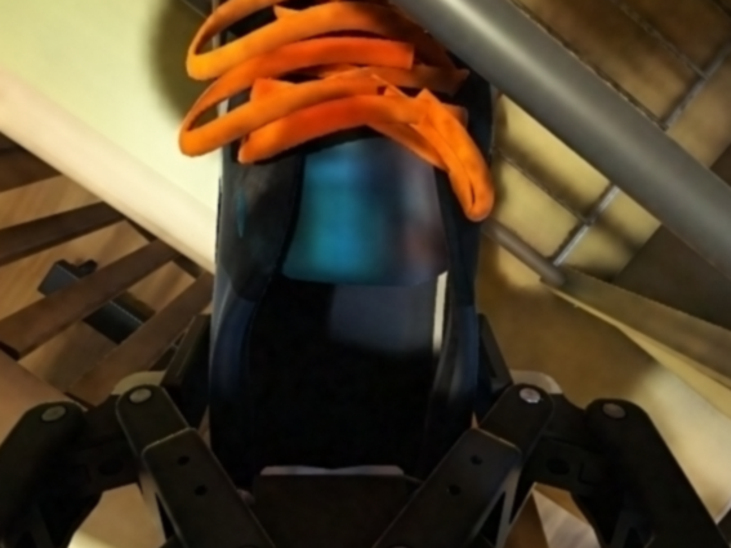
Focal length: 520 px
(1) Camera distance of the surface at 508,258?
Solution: 307 mm.
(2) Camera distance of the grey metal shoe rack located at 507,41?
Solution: 69 mm.
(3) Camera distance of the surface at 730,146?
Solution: 295 mm.
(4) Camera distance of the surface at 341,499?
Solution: 105 mm.
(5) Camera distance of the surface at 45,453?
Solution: 112 mm.
